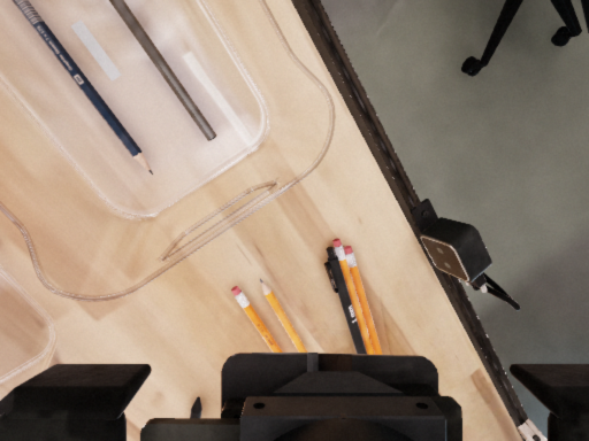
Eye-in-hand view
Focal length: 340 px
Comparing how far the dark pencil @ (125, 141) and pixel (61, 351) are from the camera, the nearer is the dark pencil @ (125, 141).
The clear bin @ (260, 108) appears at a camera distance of 27 cm.
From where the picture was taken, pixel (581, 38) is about 130 cm away.
